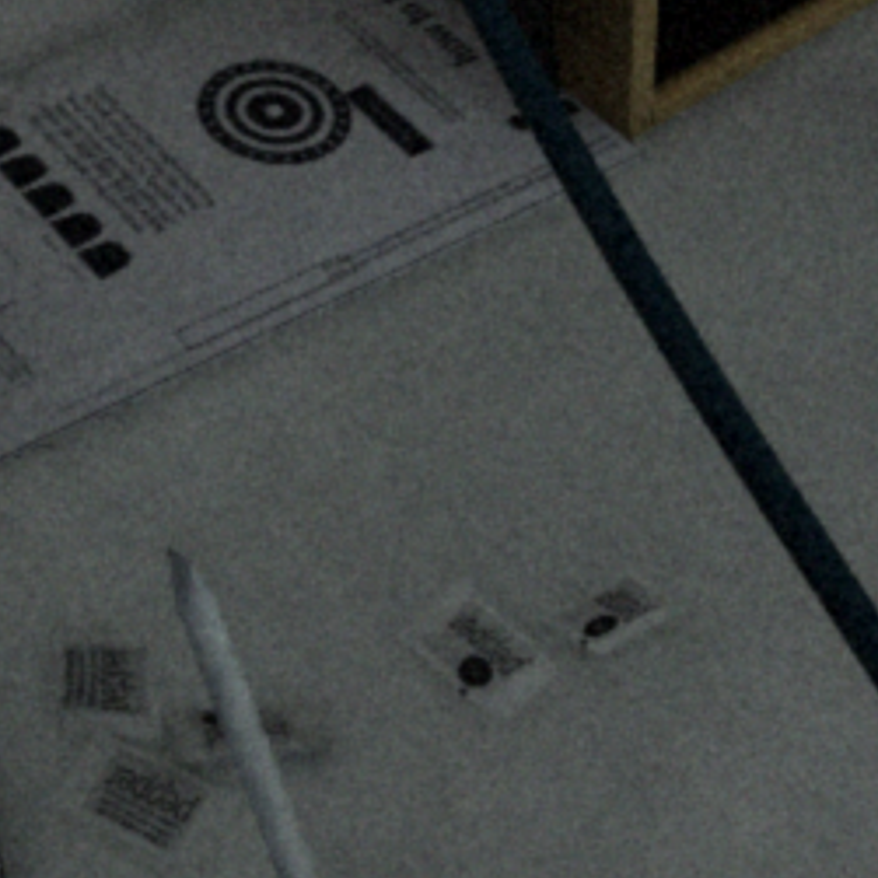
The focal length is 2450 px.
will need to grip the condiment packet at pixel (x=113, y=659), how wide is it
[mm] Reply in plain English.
The true width of the condiment packet at pixel (x=113, y=659) is 23mm.
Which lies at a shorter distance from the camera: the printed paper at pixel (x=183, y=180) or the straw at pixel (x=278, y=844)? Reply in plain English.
Comparing the printed paper at pixel (x=183, y=180) with the straw at pixel (x=278, y=844), the nearer to the camera is the straw.
